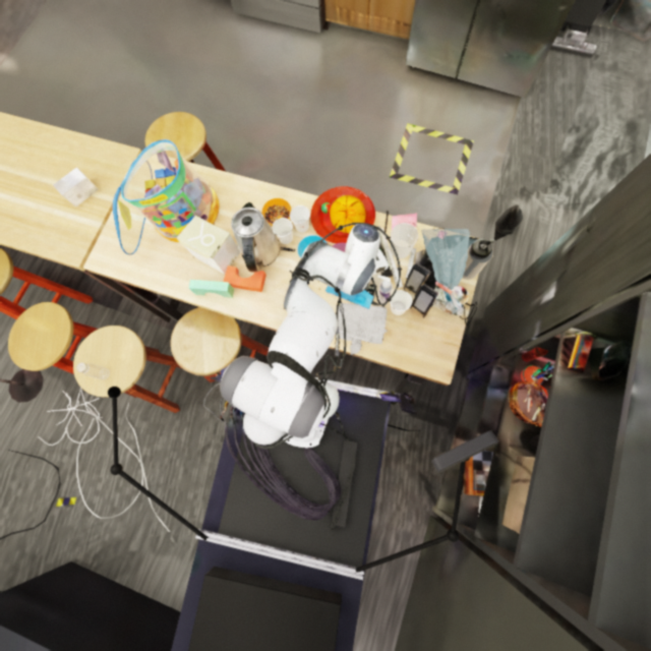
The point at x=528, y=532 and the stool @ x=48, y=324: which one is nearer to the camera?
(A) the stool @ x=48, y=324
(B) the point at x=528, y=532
(B)
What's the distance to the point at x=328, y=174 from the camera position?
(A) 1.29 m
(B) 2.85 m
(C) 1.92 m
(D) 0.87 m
(B)
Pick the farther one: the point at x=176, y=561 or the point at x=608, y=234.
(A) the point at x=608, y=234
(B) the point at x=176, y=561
(B)
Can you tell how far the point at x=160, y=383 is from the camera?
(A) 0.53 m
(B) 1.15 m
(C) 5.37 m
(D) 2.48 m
(D)
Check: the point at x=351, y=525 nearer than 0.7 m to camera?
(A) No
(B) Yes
(A)
